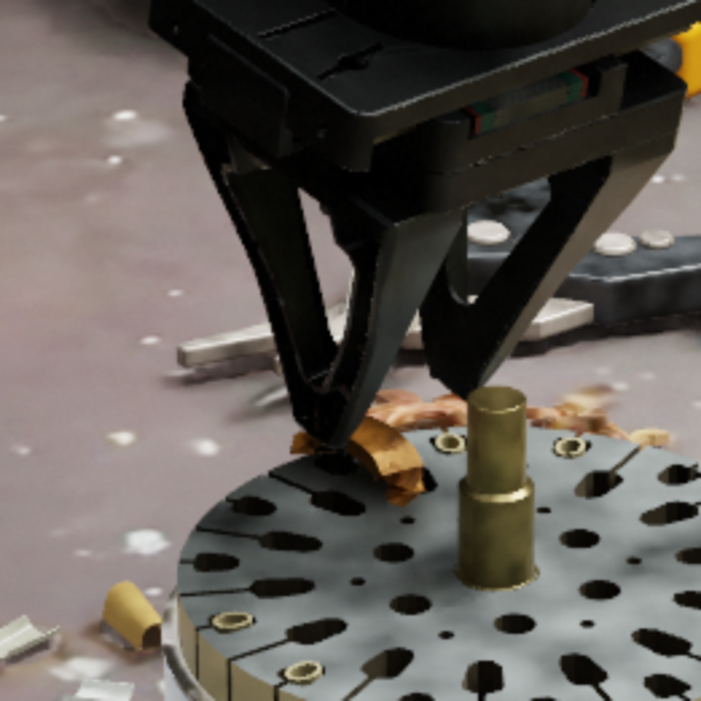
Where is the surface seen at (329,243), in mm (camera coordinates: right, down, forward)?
(-6, -28, 1580)

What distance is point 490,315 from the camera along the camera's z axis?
1223 millimetres

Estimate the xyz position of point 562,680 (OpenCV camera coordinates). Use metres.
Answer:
(0.040, 0.063, 1.161)

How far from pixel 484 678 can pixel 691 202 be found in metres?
0.45

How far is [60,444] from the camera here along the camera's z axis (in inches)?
58.09

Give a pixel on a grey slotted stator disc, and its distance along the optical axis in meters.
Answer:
(299, 619), 1.184 meters

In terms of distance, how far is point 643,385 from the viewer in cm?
150.0

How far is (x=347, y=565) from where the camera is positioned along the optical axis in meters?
1.20

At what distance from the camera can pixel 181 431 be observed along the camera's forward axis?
148.1cm

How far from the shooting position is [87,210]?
1.60 m

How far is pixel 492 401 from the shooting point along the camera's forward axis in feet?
3.88

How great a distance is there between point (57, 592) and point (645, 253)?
20.4 cm

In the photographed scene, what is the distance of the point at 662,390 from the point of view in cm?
149.7
